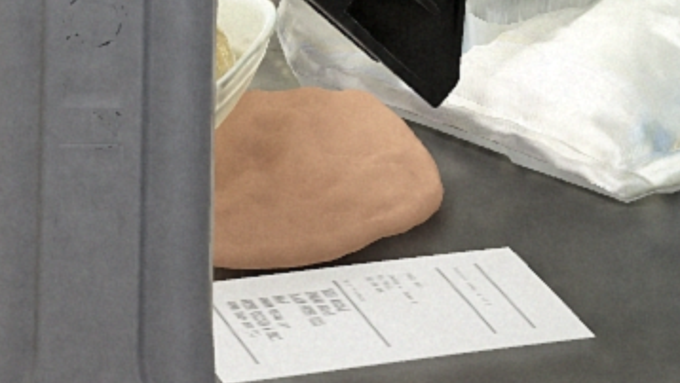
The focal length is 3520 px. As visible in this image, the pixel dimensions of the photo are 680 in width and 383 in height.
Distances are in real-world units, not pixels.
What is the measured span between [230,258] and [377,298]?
0.06 metres

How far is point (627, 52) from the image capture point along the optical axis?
1.34 metres

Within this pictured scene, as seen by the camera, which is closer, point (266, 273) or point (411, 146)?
point (266, 273)

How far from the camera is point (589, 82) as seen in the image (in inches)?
52.40

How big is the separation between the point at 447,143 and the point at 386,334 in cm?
18.8

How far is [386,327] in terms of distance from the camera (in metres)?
1.18

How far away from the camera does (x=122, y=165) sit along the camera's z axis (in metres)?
0.70

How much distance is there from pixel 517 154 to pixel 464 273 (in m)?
0.11

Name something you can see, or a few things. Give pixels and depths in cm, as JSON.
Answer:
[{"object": "white paper order receipt", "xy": [489, 281], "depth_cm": 121.6}]

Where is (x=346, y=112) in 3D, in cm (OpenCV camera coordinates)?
(0.3, -3.0, 134.7)

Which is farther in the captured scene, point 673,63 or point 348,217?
point 673,63

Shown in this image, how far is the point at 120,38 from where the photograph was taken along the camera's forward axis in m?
0.70

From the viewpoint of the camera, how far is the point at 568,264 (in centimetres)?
123.9

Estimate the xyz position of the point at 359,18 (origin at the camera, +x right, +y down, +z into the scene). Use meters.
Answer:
(0.006, -0.055, 1.120)

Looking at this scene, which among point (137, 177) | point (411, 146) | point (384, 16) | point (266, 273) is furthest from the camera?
point (411, 146)

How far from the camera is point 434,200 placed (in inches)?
50.24

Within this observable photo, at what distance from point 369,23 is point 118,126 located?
0.43m

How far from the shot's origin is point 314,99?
1364 mm
